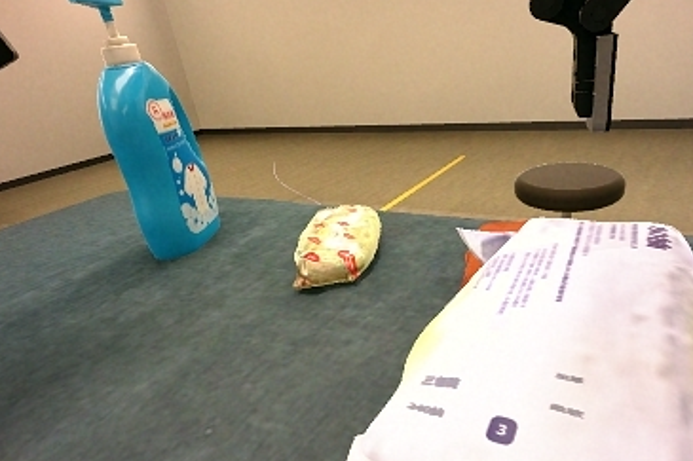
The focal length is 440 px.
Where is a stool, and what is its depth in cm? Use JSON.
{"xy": [566, 192], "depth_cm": 128.4}
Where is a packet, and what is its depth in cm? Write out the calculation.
Location: (354, 241)
Endpoints: (296, 250), (377, 241)
Span in pixels = sqrt((377 - 296)^2 + (250 - 241)^2) = 81 px
Real span: about 8.3 cm
Depth = focal length * real span / span in pixels = 440 * 8.3 / 81 = 45.1 cm
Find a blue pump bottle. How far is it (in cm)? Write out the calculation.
Location: (177, 175)
Endpoints: (122, 64), (194, 252)
Span in pixels = sqrt((194 - 122)^2 + (252 - 64)^2) = 201 px
Real span: about 21.7 cm
Depth = focal length * real span / span in pixels = 440 * 21.7 / 201 = 47.5 cm
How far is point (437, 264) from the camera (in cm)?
44.0
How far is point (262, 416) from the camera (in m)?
0.284
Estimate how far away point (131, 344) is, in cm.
37.7
